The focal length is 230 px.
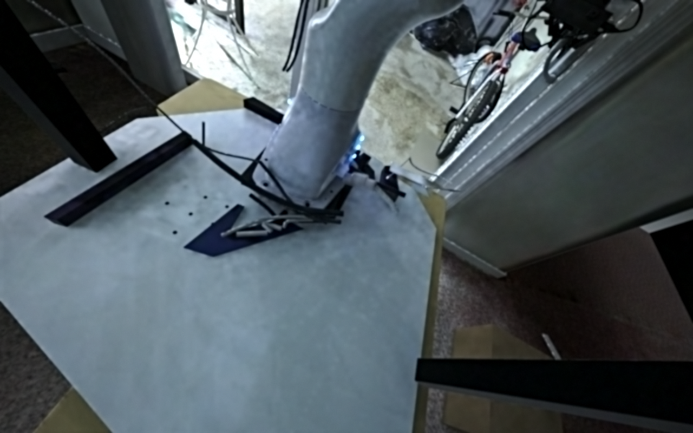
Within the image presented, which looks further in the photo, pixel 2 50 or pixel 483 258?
pixel 483 258

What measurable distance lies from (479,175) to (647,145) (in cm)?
47.5

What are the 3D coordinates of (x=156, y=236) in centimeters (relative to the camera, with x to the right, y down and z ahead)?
(-29.6, 3.2, 36.2)

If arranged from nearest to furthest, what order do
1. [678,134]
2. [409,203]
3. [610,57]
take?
[409,203]
[610,57]
[678,134]

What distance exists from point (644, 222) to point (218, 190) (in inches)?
58.75

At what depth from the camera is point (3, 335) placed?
2.381ft

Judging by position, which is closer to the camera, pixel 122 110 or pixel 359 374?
pixel 359 374

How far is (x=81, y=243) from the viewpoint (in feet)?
1.07

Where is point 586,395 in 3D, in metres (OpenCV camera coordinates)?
(0.187, 0.140, 0.181)

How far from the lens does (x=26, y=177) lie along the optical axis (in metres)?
0.96

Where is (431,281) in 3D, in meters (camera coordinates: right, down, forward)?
(0.182, 0.139, 0.494)

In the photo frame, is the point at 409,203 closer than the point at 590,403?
No

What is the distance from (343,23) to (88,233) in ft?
1.47

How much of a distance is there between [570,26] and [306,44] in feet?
2.44

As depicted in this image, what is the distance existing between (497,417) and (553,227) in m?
0.83

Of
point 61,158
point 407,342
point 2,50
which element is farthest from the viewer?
point 61,158

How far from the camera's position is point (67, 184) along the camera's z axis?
359mm

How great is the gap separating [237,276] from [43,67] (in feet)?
1.11

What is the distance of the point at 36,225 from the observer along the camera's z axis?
32.2cm

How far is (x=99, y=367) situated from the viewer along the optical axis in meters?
0.27

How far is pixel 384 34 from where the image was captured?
257mm

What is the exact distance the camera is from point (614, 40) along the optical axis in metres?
0.62

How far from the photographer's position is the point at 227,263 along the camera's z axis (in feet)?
1.23
